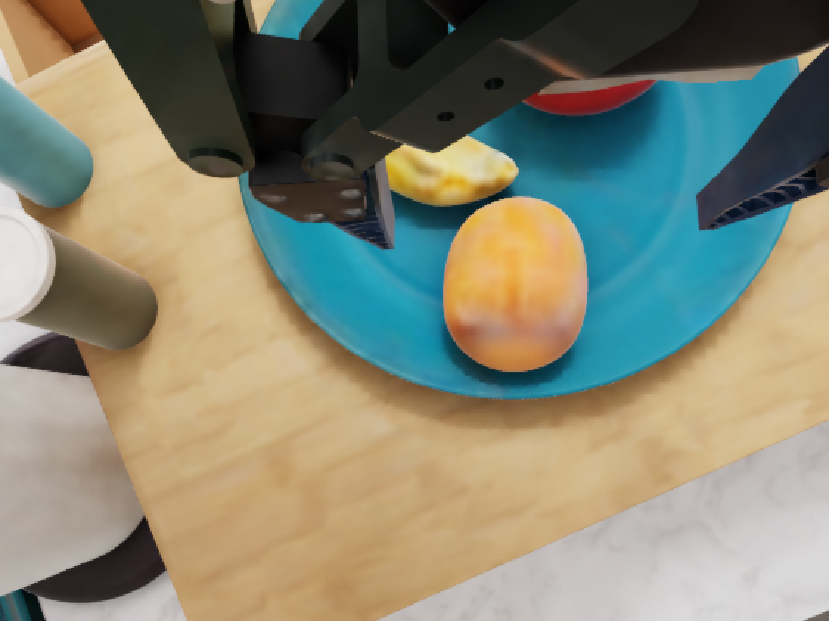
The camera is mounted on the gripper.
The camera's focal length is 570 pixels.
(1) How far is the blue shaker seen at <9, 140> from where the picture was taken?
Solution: It's about 0.24 m away.
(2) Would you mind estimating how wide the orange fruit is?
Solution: Roughly 0.06 m.
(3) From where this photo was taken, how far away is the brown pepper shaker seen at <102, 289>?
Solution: Approximately 0.24 m.
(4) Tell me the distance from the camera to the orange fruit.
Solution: 0.22 m, roughly.
